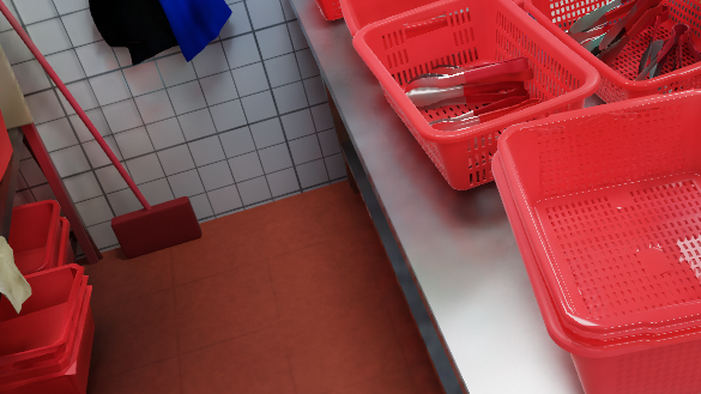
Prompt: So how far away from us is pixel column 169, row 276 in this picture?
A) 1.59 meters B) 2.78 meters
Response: B

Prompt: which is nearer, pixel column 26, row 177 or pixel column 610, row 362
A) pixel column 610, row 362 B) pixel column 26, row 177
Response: A

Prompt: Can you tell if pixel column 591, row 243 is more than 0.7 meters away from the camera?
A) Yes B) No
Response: A

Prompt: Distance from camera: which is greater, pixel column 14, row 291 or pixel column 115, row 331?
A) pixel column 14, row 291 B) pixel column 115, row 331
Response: B

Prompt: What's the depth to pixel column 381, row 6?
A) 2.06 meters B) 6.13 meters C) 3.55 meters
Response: A

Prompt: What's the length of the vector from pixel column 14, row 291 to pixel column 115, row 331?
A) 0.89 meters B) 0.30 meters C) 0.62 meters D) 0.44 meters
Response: C

